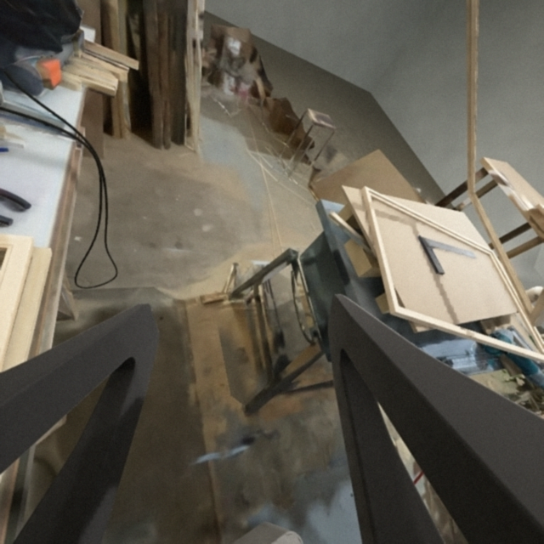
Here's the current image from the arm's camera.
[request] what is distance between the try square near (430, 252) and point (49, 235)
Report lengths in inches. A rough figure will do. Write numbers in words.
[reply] Thirty-five inches.
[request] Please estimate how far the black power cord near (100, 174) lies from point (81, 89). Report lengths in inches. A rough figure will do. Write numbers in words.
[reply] Eight inches.
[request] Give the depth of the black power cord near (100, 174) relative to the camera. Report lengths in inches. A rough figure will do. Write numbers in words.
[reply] Twenty-six inches.
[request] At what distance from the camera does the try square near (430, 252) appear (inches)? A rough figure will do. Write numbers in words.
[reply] Thirty-two inches.
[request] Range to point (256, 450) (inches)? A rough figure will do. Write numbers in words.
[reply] Forty-seven inches.
